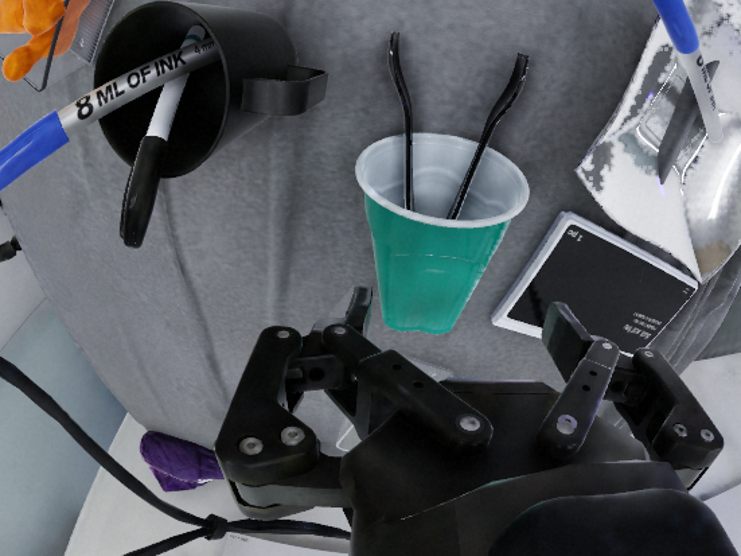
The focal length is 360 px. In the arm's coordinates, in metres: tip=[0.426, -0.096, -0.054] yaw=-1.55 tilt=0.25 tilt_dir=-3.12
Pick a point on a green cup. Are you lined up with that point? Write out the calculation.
Green cup: pixel (439, 261)
Where the gripper would land: (455, 273)
Gap right in the picture ≈ -0.011 m
Gap up in the picture ≈ 0.009 m
Picture right, in the arm's axes = (cos(yaw), sin(yaw)) = (cos(-1.55), sin(-1.55)) = (0.021, -1.000)
Picture up, in the arm's axes = (-sin(yaw), cos(yaw)) = (1.000, 0.021)
Move = gap right × picture right + gap up × picture up = -0.011 × (0.021, -1.000) + 0.009 × (1.000, 0.021) = (0.009, 0.011) m
Target = tip + move = (0.426, -0.096) + (0.009, 0.011) = (0.435, -0.085) m
Length of the move = √(0.009² + 0.011²) = 0.014 m
Lined up (within 0.02 m)? 0.014 < 0.02, so yes
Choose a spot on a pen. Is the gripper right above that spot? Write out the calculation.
Pen: pixel (706, 92)
Where the gripper would land: (455, 273)
Gap right in the picture ≈ 0.155 m
Gap up in the picture ≈ 0.134 m
Picture right, in the arm's axes = (cos(yaw), sin(yaw)) = (cos(-1.55), sin(-1.55)) = (0.021, -1.000)
Picture up, in the arm's axes = (-sin(yaw), cos(yaw)) = (1.000, 0.021)
Move = gap right × picture right + gap up × picture up = 0.155 × (0.021, -1.000) + 0.134 × (1.000, 0.021) = (0.137, -0.152) m
Target = tip + move = (0.426, -0.096) + (0.137, -0.152) = (0.563, -0.248) m
Length of the move = √(0.137² + (-0.152)²) = 0.205 m
Lined up (within 0.02 m)? 0.205 ≥ 0.02, so no
